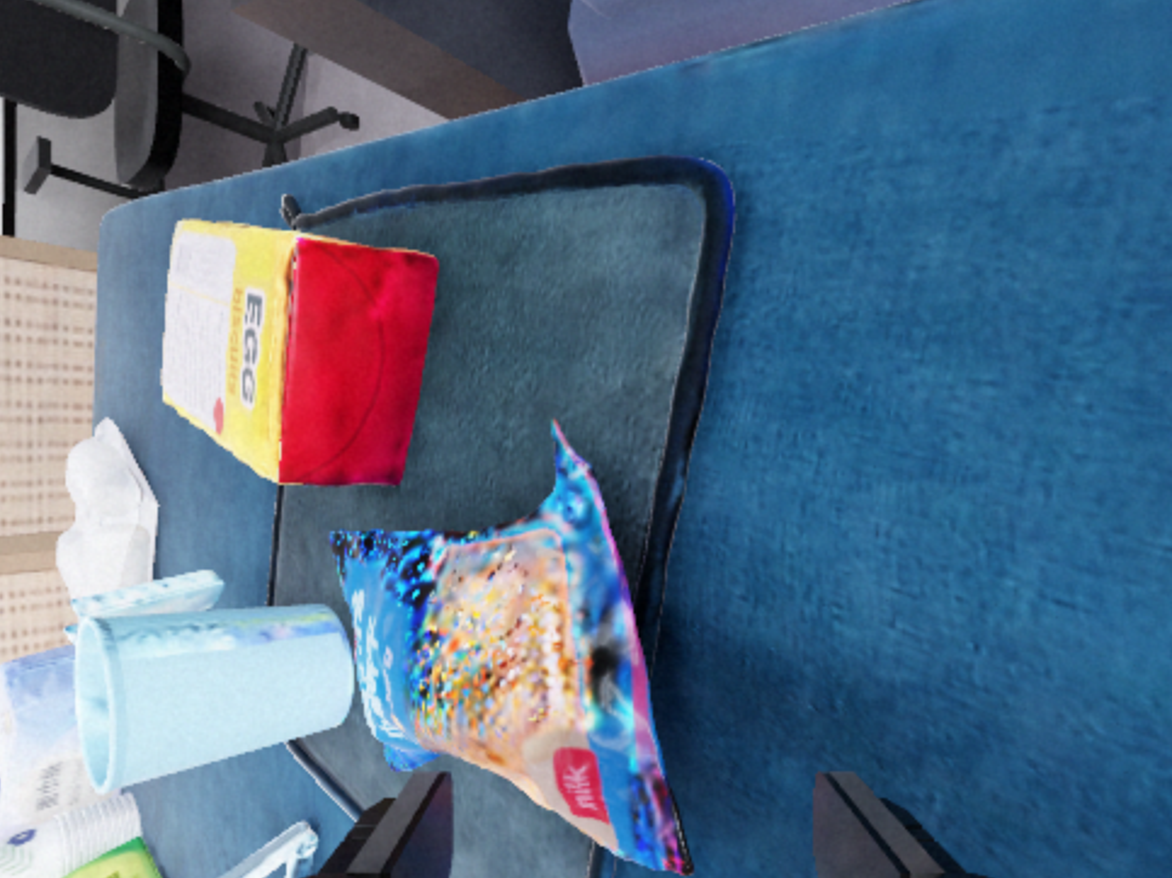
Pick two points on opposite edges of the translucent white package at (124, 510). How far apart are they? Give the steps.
Physical size ≈ 7.5 cm
Endpoints: (77, 507), (157, 513)
Size in pixels = sqrt((157 - 77)^2 + (513 - 507)^2) = 80 px
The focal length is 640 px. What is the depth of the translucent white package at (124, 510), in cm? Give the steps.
Distance from the camera = focal length * physical size / size in pixels = 640 * 7.5 / 80 = 60.0 cm
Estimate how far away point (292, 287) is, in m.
0.239
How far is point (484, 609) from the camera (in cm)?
19.6
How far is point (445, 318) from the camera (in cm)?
26.9
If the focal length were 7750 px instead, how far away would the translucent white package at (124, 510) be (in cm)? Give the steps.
Distance from the camera = focal length * physical size / size in pixels = 7750 * 7.5 / 80 = 726.6 cm
